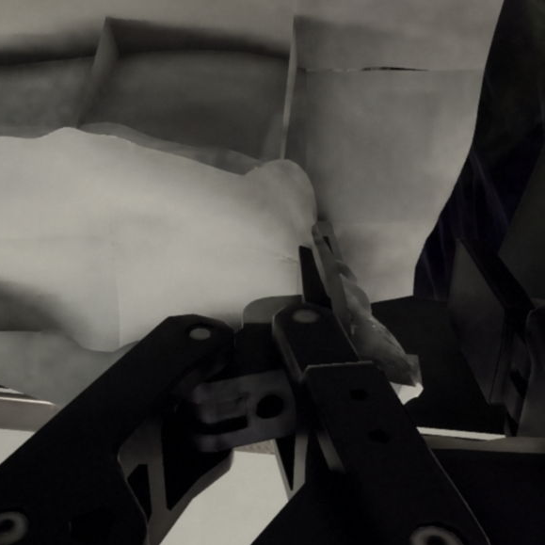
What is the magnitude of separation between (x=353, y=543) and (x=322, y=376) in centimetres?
2.5

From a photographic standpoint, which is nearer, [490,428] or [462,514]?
[462,514]

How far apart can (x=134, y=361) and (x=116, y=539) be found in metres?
0.036

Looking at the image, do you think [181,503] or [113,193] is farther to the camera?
[113,193]

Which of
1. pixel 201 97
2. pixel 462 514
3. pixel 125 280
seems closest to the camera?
pixel 462 514

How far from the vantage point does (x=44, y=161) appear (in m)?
0.163

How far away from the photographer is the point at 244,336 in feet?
0.425

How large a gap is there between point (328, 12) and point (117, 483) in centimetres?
11.1

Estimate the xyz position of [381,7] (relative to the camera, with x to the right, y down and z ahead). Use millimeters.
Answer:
(23, -57, 153)

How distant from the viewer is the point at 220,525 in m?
0.289

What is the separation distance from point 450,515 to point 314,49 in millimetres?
116

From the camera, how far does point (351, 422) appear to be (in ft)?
0.302

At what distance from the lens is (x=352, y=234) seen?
184 mm

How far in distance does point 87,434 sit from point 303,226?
7.4cm

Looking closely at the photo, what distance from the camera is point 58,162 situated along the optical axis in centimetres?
16.3

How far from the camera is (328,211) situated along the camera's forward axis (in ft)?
0.601

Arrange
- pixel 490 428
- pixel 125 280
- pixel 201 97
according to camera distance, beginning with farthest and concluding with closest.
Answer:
1. pixel 490 428
2. pixel 125 280
3. pixel 201 97

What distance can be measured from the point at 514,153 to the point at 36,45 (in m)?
0.333

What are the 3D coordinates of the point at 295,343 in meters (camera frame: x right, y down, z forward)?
(0.004, 0.012, 0.117)

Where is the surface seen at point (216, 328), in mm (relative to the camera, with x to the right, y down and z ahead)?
(-10, 10, 121)

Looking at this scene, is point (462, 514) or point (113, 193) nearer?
point (462, 514)

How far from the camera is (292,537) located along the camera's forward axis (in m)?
0.083

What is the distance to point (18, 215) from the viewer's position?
0.170 metres
